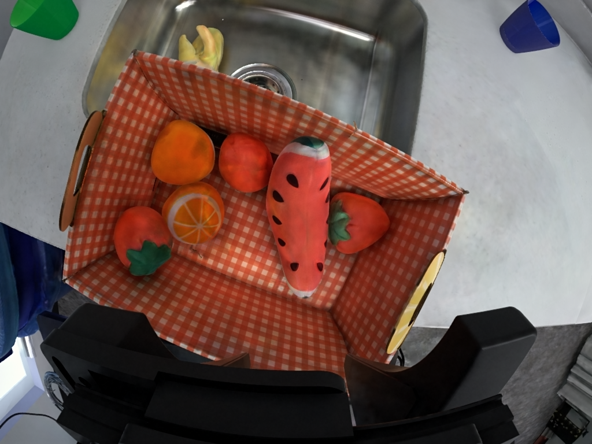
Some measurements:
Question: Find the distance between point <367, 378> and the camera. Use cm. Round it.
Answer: 10

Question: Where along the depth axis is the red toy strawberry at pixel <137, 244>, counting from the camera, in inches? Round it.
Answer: 7

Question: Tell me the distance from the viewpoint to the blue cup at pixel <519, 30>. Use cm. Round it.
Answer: 21

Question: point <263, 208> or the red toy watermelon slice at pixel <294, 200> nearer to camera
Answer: red toy watermelon slice at pixel <294, 200>

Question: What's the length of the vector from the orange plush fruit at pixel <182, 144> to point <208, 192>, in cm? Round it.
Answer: 4

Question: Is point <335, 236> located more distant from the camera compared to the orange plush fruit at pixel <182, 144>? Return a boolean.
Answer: true

